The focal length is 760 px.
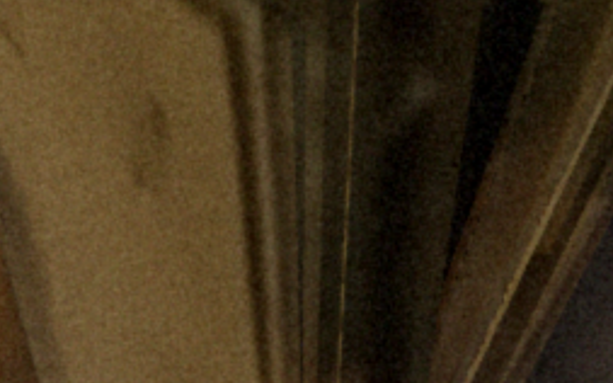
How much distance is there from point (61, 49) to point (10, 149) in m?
0.079

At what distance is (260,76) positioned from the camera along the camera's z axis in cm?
6.1

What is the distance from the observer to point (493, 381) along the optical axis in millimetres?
189

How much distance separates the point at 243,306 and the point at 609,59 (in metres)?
0.072

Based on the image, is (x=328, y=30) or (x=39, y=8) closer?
(x=328, y=30)

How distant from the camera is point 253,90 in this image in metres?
0.063

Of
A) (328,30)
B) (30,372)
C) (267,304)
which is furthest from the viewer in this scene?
(30,372)

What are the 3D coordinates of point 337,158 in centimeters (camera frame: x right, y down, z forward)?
(0.2, -0.3, 6.1)

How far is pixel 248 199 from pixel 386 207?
0.52 inches

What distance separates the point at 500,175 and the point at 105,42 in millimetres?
57

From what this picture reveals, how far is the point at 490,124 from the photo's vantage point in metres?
0.102

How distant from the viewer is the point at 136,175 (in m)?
0.098

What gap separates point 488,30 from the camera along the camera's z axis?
95 millimetres

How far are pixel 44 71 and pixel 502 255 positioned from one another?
80 mm

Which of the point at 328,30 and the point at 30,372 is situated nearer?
the point at 328,30

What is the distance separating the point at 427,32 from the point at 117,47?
0.135 feet

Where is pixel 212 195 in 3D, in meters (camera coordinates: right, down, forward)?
(-0.010, 0.000, 0.079)

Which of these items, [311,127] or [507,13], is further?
[507,13]

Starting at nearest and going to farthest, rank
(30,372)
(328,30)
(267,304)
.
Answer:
1. (328,30)
2. (267,304)
3. (30,372)

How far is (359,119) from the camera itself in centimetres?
6.0

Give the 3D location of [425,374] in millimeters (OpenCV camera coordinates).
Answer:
(13, 20, 87)

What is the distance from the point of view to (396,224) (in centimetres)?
7.0

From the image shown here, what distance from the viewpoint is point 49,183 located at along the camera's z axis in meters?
0.146
